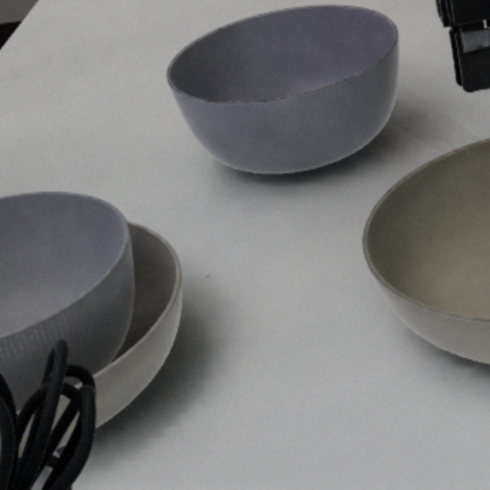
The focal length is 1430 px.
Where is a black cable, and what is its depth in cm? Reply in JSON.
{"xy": [20, 470], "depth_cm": 49.7}
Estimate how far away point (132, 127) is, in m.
1.13
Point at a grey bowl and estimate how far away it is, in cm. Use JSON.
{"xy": [317, 108], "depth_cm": 95.6}
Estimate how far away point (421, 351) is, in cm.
79.7
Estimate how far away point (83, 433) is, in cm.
47.1
